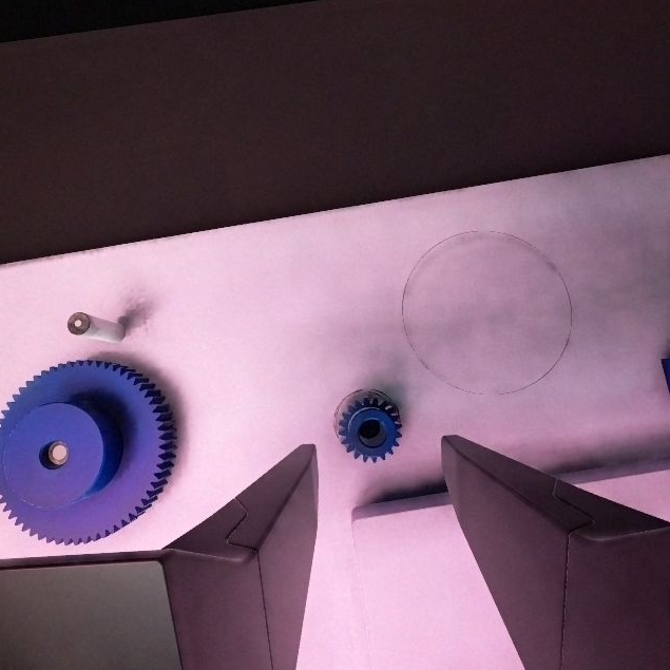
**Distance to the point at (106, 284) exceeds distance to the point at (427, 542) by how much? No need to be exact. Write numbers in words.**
Three centimetres.

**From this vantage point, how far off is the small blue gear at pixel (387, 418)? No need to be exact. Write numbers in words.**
Twelve centimetres.

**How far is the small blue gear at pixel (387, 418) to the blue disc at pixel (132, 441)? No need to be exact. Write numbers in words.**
Nine centimetres.

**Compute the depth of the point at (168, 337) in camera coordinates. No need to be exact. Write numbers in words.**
Fifteen centimetres.

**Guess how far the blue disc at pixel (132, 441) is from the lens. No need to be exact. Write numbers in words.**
Fourteen centimetres.

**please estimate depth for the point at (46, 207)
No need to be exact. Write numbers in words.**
Seventeen centimetres.

